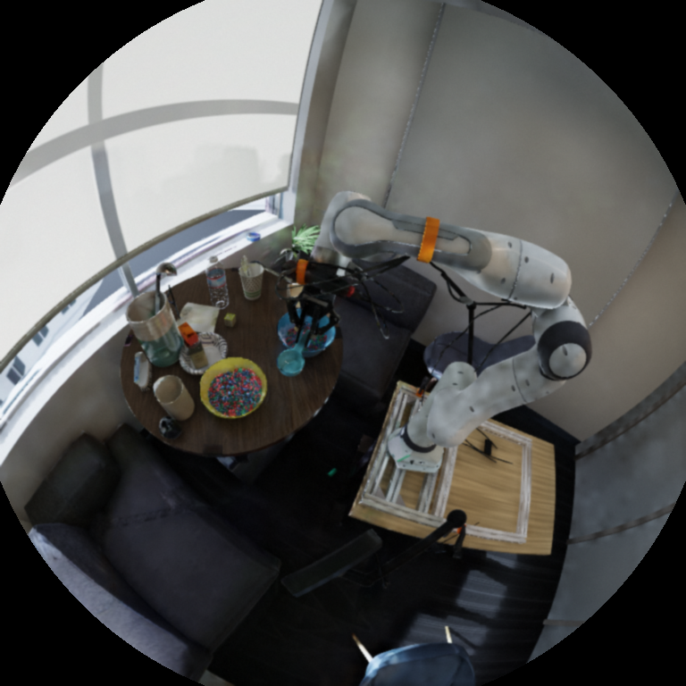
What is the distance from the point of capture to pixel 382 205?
1.611 metres

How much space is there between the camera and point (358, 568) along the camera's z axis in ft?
3.560

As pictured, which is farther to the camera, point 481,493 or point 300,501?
point 300,501

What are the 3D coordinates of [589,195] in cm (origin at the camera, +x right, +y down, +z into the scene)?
(145.5, -87.1, 80.0)

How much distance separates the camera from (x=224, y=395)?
592 mm

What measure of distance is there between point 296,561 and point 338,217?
1.627 meters

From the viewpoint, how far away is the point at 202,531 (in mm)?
819

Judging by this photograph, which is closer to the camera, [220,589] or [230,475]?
[220,589]

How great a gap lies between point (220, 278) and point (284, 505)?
4.263ft

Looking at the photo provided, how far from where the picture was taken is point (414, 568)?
1.105 metres

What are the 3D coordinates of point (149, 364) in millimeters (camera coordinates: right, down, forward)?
(-585, 66, 614)

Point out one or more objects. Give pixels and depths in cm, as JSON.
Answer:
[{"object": "blue scoop", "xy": [289, 358], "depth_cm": 58.8}, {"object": "cream container", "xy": [179, 403], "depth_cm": 49.7}, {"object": "water bottle", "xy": [219, 295], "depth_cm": 77.2}, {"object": "yellow bowl", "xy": [236, 362], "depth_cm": 63.9}, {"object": "potted plant", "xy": [293, 252], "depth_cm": 173.0}]

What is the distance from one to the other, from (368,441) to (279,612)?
126.7 cm

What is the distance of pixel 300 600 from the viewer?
896 mm

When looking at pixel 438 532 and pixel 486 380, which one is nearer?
pixel 438 532

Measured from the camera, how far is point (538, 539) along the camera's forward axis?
2.081 ft

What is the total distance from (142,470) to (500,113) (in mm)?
2739

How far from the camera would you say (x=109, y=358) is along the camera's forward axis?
0.868 metres
